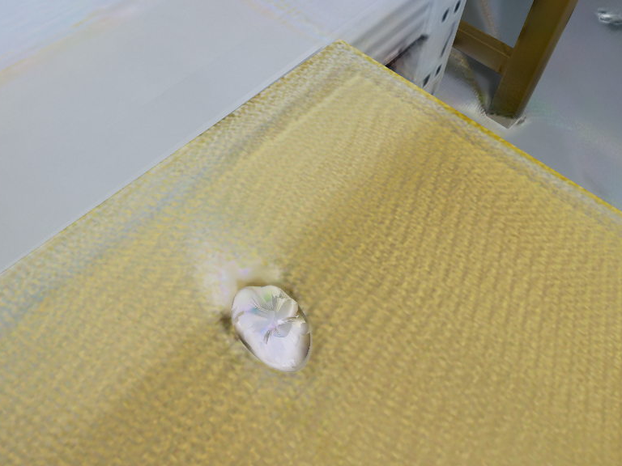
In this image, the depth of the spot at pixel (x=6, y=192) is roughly 251 millimetres.
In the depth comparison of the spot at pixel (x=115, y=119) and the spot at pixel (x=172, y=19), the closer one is the spot at pixel (x=115, y=119).
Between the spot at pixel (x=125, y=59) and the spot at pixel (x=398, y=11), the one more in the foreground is the spot at pixel (x=125, y=59).
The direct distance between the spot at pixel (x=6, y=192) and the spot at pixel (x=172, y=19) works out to 134 millimetres.
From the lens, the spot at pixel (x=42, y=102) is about 282 millimetres away.
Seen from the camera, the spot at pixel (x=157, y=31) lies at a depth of 315 millimetres.
